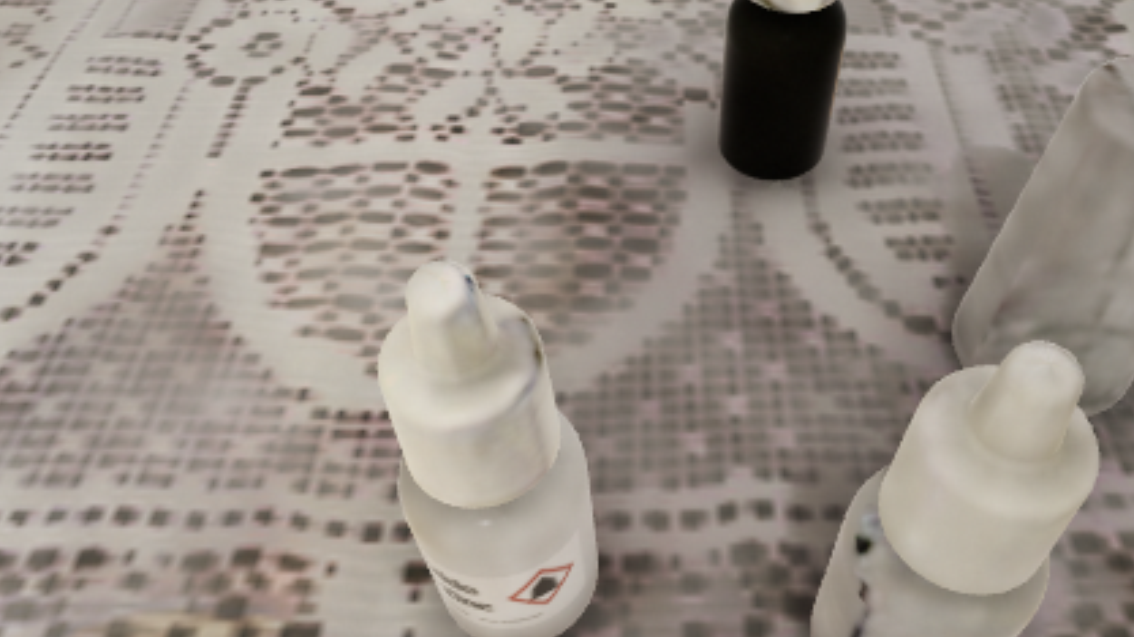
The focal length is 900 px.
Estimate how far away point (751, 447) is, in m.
0.152
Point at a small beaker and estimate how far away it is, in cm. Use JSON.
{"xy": [1102, 281], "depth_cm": 13.1}
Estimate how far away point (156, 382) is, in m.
0.161
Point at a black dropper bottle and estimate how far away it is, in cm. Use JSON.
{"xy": [776, 132], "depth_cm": 18.0}
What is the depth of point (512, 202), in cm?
19.0
